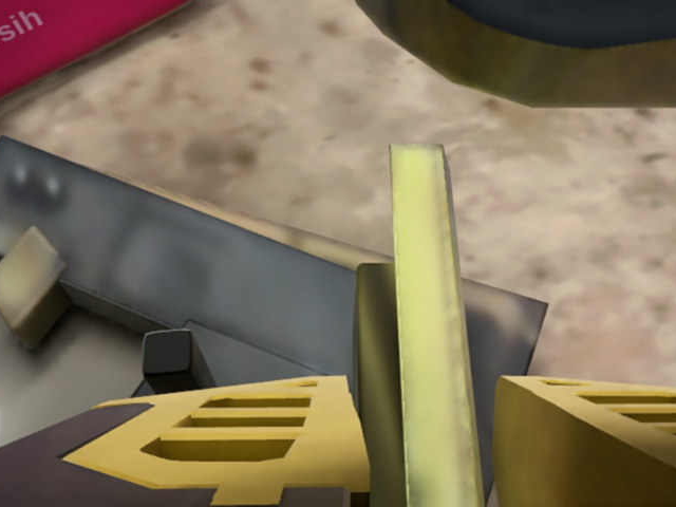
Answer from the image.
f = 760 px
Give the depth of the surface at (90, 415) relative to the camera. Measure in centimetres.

6.8 centimetres or so.

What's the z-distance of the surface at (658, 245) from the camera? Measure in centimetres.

Estimated at 17.4 centimetres.

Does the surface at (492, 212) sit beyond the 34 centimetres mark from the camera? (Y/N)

N.

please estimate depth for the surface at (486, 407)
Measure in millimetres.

Maybe 142 millimetres.

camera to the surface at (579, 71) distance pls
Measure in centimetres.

About 1.8 centimetres.

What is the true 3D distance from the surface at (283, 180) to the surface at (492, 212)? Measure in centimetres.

That's roughly 5.6 centimetres.

